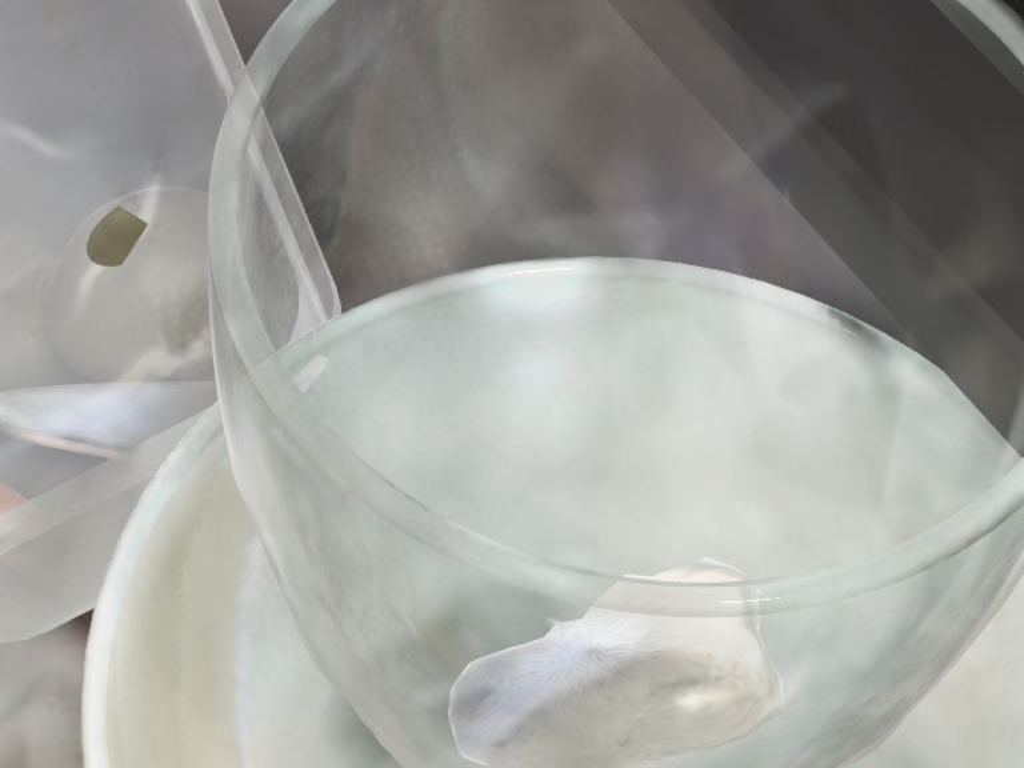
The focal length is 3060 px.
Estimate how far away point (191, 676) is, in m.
0.44
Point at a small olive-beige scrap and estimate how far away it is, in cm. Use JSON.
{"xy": [112, 228], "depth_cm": 51.0}
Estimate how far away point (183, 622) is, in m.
0.43
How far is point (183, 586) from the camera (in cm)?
43.2
